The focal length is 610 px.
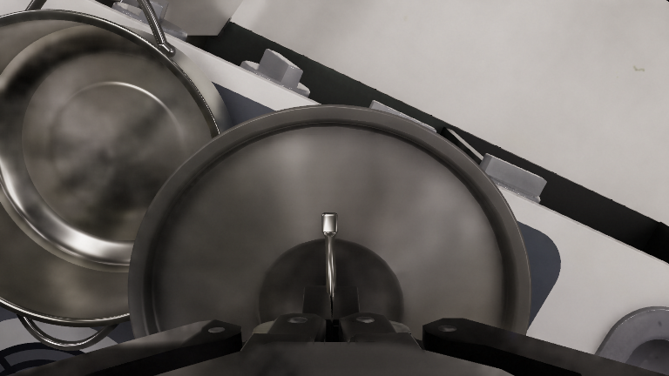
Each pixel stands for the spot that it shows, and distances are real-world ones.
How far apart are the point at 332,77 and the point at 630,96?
39.4 centimetres

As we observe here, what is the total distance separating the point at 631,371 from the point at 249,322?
0.112 metres

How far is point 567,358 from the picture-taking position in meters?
0.112

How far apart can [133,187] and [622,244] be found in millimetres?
232

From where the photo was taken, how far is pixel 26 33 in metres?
0.238

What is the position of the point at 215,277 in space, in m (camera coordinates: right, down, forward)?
(-0.036, 0.027, 0.185)

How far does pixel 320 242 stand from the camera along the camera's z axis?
17.9cm

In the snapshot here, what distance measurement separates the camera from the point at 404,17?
76.8 centimetres

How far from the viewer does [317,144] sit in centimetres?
17.7

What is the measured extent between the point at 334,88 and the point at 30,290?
501mm

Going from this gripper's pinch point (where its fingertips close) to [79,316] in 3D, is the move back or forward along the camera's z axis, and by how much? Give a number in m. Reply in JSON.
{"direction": "forward", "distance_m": 0.061}

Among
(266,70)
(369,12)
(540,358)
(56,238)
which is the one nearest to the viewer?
(540,358)

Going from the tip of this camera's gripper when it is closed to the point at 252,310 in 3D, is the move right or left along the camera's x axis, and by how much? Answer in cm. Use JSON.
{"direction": "left", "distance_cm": 2.4}

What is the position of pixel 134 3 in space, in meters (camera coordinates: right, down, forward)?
(-0.120, -0.111, 0.366)

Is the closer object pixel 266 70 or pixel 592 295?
pixel 592 295

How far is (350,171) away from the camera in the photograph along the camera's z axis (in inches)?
7.00

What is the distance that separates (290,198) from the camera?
17.9 cm

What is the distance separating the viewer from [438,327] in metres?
0.130

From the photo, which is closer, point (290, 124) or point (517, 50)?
point (290, 124)

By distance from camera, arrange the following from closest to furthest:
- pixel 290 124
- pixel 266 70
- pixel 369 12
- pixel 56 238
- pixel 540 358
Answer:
pixel 540 358, pixel 290 124, pixel 56 238, pixel 266 70, pixel 369 12

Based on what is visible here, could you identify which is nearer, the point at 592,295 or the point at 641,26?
the point at 592,295

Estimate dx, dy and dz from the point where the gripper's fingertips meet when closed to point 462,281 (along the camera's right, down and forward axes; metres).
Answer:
(0.040, -0.011, 0.005)

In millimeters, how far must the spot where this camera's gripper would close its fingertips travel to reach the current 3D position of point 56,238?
168

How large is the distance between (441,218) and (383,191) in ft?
0.064

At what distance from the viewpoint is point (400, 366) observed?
0.044 m

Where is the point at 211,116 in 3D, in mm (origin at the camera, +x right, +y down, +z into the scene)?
(-44, -26, 220)

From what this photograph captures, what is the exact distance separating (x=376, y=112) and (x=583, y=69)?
697 mm
